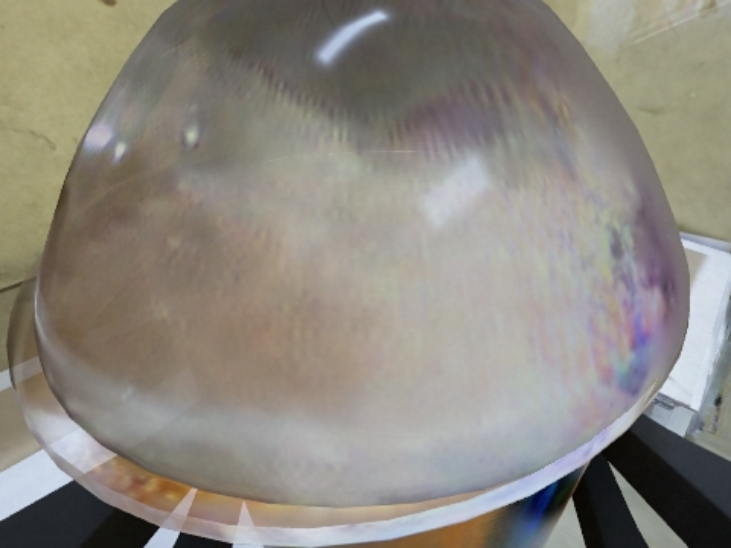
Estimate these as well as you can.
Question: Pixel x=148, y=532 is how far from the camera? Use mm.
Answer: 72 millimetres

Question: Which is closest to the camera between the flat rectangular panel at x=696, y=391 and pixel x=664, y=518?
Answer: Pixel x=664, y=518

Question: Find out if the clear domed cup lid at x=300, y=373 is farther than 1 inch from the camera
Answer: Yes

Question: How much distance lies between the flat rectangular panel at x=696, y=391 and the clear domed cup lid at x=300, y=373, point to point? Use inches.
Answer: 12.5 inches

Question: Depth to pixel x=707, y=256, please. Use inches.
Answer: 15.3 inches

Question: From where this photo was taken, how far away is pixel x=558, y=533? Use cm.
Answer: 25.6 centimetres

